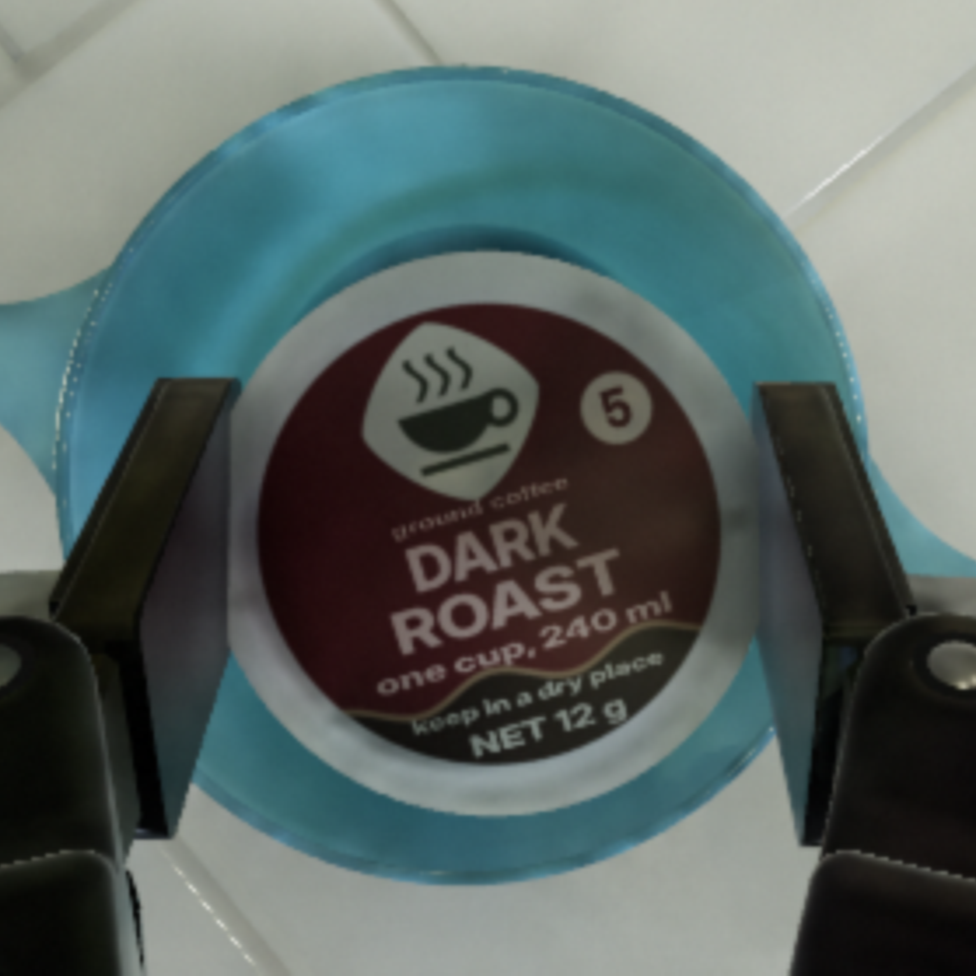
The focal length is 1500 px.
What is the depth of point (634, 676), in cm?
13.2
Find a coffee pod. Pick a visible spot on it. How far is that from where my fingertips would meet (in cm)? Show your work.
Where the fingertips would meet: pixel (492, 457), depth ≈ 14.3 cm
Coffee pod: pixel (547, 481), depth ≈ 13.1 cm
Ahead = object depth − fingertip depth = 13.1 − 14.3 = -1.2 cm
Right of the fingertips ≈ 0.5 cm
Down from the fingertips ≈ 0.1 cm
Distance = √(ahead² + right² + down²) = √((-1.2)² + 0.5² + 0.1²) = 1.3 cm
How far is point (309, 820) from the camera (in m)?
0.181
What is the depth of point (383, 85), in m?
0.177
